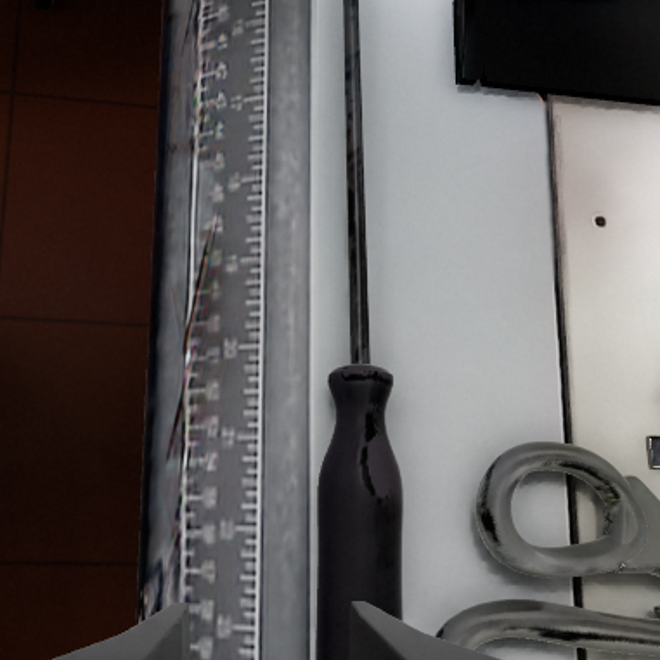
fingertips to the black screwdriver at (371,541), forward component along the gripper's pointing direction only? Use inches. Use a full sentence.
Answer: Depth-wise, along the approach, the black screwdriver at (371,541) lies in front of the fingers by 2.5 in.
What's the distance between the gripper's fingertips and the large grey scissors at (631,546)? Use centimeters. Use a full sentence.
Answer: The straight-line distance between the gripper tips and the large grey scissors at (631,546) is 13.0 cm.
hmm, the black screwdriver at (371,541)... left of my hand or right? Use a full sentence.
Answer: The side of the gripper that the black screwdriver at (371,541) is on is the right.
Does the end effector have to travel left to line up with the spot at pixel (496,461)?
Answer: No
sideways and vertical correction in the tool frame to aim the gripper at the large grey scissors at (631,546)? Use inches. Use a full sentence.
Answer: Aligning the claw with the large grey scissors at (631,546) in the end effector's frame takes 3.9 in to the right and 0.9 in down.
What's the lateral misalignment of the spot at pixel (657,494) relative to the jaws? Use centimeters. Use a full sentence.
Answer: The TCP must translate sideways to align with the spot at pixel (657,494), by 11.5 cm to the right.
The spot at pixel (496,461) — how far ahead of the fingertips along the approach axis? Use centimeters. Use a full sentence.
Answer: Along the gripper's pointing direction, the spot at pixel (496,461) lies ahead of the fingertips by 9.0 cm.
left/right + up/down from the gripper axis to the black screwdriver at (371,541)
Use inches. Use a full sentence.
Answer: Aligning the claw with the black screwdriver at (371,541) in the end effector's frame takes 1.0 in to the right and 0.5 in down.
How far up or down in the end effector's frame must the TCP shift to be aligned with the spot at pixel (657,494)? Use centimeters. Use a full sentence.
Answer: In the end effector's frame, the vertical correction needed to align with the spot at pixel (657,494) is 1.8 cm down.
